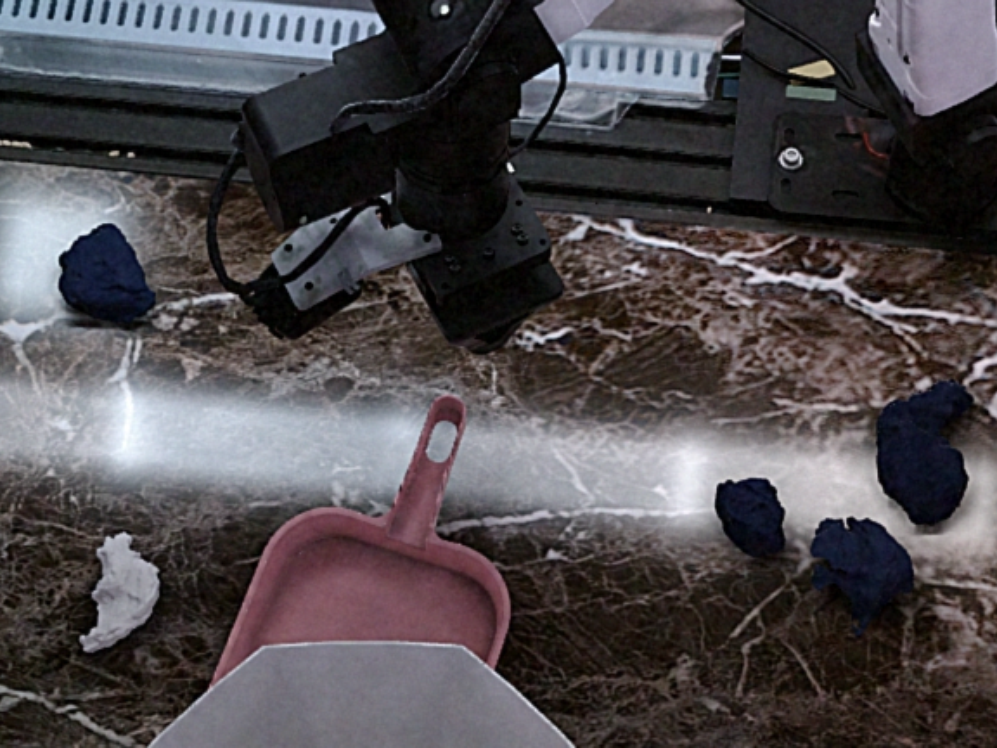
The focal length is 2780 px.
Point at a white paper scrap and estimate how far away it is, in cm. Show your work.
Pixel: (123, 567)
Edges: (96, 590), (155, 601)
Apparent size = sqrt((155 - 96)**2 + (601 - 590)**2) = 60 px
Physical size ~ 3.4 cm
Distance = focal length * physical size / apparent size = 2780 * 3.4 / 60 = 157.5 cm
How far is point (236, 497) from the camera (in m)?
1.555
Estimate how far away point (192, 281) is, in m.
1.620
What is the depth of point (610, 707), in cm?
149.6
